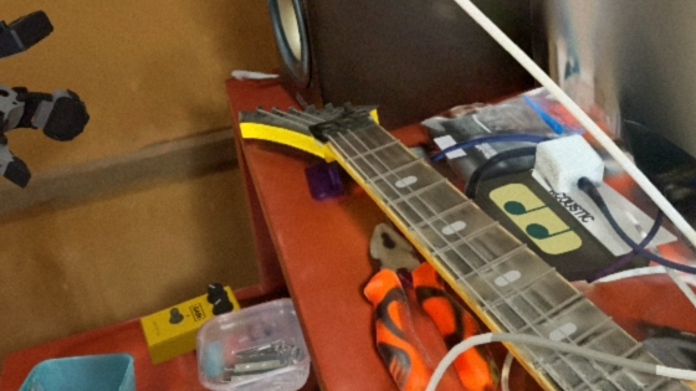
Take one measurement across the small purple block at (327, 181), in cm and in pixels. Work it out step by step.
Real span ≈ 2.6 cm
Opposite edges: (308, 187), (339, 178)
Span in the image = √((339 − 308)² + (187 − 178)²) = 32 px
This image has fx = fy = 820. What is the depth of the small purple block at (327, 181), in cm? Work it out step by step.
Distance = focal length × real span ÷ span in the image = 820 × 2.6 ÷ 32 = 66.6 cm
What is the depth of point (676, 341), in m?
0.449
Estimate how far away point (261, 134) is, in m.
0.709
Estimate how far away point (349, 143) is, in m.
0.577
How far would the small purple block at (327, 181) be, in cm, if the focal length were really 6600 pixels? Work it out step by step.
Distance = focal length × real span ÷ span in the image = 6600 × 2.6 ÷ 32 = 536.2 cm
